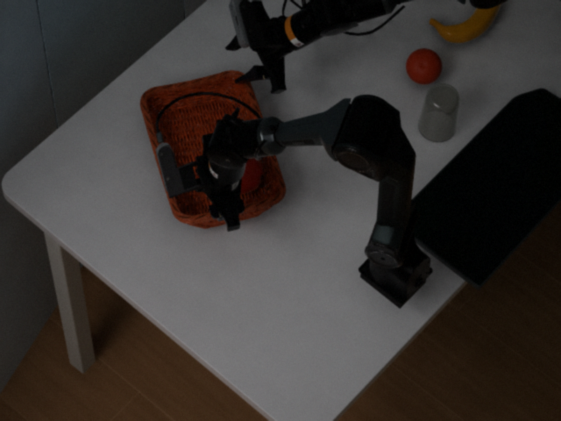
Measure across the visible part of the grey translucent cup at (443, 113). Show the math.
Real span: about 6.4 cm
Edges: (421, 110), (458, 115)
Span in pixels = sqrt((458 - 421)^2 + (115 - 110)^2) = 37 px
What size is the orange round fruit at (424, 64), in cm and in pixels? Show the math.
Real span: about 6.5 cm
Edges: (424, 48), (424, 85)
Span in pixels = 85 - 48 = 37 px
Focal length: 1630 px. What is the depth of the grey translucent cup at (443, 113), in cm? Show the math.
Distance from the camera = focal length * real span / span in pixels = 1630 * 6.4 / 37 = 281.9 cm
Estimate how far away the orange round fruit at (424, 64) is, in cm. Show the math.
Distance from the camera = focal length * real span / span in pixels = 1630 * 6.5 / 37 = 286.4 cm
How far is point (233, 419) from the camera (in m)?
3.399
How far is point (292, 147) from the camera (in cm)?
285.4
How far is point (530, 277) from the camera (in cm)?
358.9
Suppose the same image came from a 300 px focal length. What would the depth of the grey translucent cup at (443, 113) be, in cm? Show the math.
Distance from the camera = focal length * real span / span in pixels = 300 * 6.4 / 37 = 51.9 cm
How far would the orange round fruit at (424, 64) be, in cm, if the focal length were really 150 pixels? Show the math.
Distance from the camera = focal length * real span / span in pixels = 150 * 6.5 / 37 = 26.4 cm
